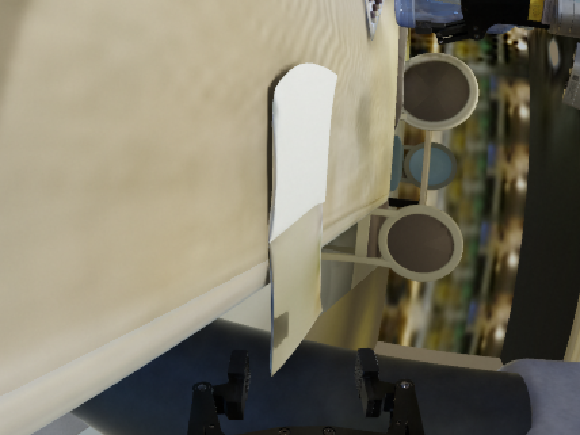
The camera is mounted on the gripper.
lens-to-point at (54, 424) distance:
50.8 cm
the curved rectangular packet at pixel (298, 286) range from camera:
21.6 cm
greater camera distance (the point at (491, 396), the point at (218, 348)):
the point at (218, 348)
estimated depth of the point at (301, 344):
31.0 cm
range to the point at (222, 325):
33.4 cm
